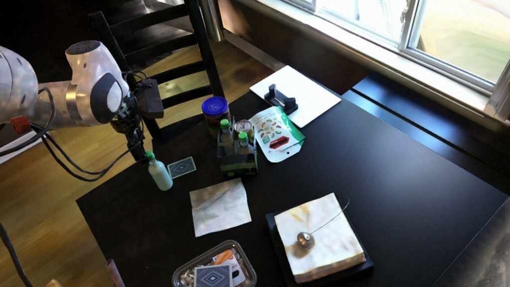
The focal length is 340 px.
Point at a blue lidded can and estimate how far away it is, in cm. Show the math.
Location: (214, 121)
Edge pixels: (206, 122), (230, 115)
Size in the image = sqrt((230 - 206)^2 + (122 - 115)^2) = 25 px
Actual size ≈ 8.3 cm
Depth = focal length * actual size / size in the image = 340 * 8.3 / 25 = 112.9 cm
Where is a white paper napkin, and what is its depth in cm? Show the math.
Location: (206, 202)
Edge pixels: (192, 214), (246, 199)
Size in the image = sqrt((246 - 192)^2 + (214 - 199)^2) = 56 px
Actual size ≈ 16.8 cm
Depth = focal length * actual size / size in the image = 340 * 16.8 / 56 = 102.0 cm
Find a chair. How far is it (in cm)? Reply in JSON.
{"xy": [100, 23], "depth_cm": 130.1}
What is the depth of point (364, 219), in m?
0.94
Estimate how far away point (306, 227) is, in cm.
85.2
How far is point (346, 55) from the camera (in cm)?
189.8
